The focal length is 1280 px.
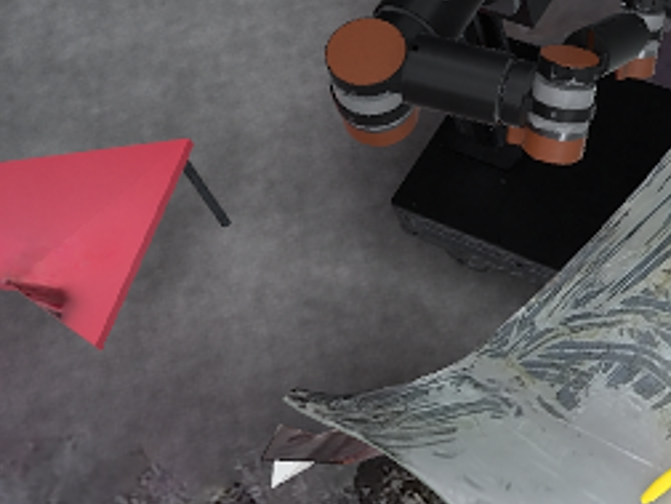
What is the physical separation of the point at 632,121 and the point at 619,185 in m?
0.170

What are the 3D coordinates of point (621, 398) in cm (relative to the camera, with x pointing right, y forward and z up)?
(42.1, 185.5, -21.7)

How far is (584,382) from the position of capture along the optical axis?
74.32 inches

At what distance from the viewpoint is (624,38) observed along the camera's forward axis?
71.74 inches

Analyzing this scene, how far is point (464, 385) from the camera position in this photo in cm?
195.2

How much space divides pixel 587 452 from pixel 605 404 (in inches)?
3.09

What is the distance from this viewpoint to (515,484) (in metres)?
1.844

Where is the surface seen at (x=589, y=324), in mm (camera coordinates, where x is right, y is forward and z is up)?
(389, 1930, -111)

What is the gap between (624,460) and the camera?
181.0 centimetres

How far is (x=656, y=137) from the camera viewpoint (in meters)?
2.748

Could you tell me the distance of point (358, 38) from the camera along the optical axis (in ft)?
6.172

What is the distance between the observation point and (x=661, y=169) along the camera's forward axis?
202.4 cm

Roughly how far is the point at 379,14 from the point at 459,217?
0.913 meters

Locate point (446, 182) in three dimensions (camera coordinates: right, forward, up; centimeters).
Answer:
(24.7, 284.7, 15.5)

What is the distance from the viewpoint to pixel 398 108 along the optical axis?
75.15 inches
